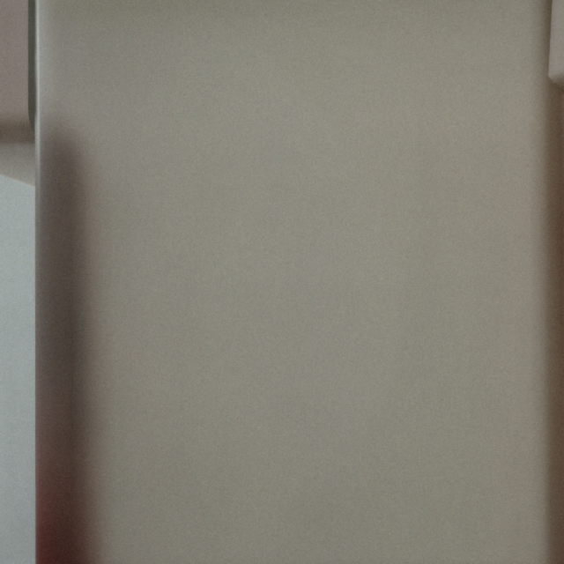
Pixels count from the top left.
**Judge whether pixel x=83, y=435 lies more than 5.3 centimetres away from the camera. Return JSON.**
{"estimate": false}

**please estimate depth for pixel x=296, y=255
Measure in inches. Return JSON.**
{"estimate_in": 1.6}

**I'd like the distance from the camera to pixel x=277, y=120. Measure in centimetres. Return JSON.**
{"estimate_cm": 4.0}

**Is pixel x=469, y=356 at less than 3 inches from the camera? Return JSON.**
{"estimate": true}

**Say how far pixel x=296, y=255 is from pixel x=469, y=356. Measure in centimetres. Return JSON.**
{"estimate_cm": 1.5}

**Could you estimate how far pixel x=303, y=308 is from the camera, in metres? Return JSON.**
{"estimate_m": 0.040}

